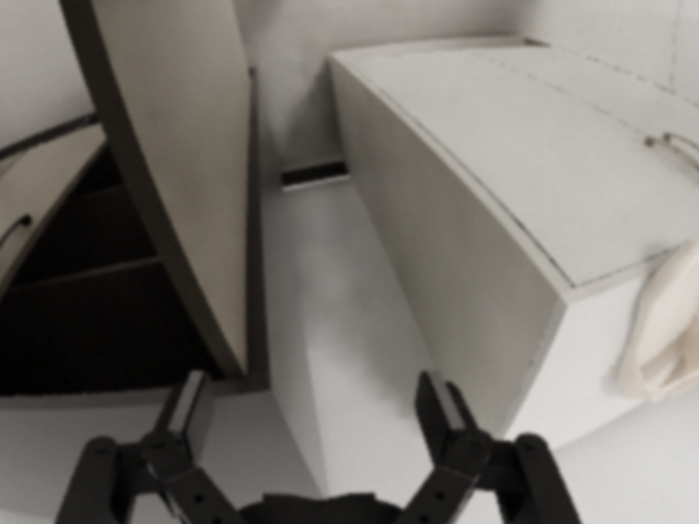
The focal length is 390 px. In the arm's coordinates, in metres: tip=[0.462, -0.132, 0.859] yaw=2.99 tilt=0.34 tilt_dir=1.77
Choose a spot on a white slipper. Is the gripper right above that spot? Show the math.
White slipper: at (695, 340)
Where the gripper would land: (263, 51)
Error right in the picture ≈ 0.385 m
Error up in the picture ≈ -0.086 m
Picture right, in the arm's axes = (cos(yaw), sin(yaw)) = (cos(2.99), sin(2.99)) = (-0.989, 0.151)
Picture up, in the arm's axes = (-sin(yaw), cos(yaw)) = (-0.151, -0.989)
Move = error right × picture right + error up × picture up = 0.385 × (-0.989, 0.151) + (-0.086) × (-0.151, -0.989) = (-0.368, 0.143) m
New position = tip + move = (0.462, -0.132) + (-0.368, 0.143) = (0.094, 0.011) m
Distance to move = √((-0.368)² + 0.143²) = 0.395 m
Lined up (within 0.02 m)? 0.395 ≥ 0.02, so no
